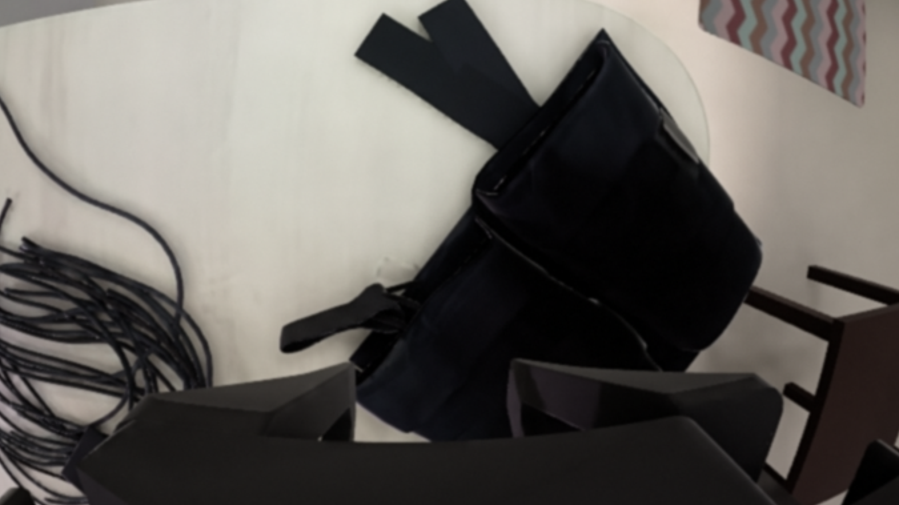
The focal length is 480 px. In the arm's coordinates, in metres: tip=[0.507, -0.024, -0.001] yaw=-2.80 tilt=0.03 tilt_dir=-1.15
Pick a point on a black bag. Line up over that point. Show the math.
Black bag: pixel (621, 196)
Spot straight below the gripper: (421, 308)
Error right in the image ≈ 0.088 m
Error up in the image ≈ 0.044 m
Image right, in the arm's axes = (cos(yaw), sin(yaw)) = (cos(-2.80), sin(-2.80)) = (-0.942, -0.335)
Image up, in the arm's axes = (-sin(yaw), cos(yaw)) = (0.335, -0.942)
Move = error right × image right + error up × image up = 0.088 × (-0.942, -0.335) + 0.044 × (0.335, -0.942) = (-0.068, -0.071) m
Goal = tip + move = (0.507, -0.024) + (-0.068, -0.071) = (0.439, -0.095) m
Distance to move = √((-0.068)² + (-0.071)²) = 0.098 m
Lined up to begin with (within 0.02 m)? 0.098 ≥ 0.02, so no
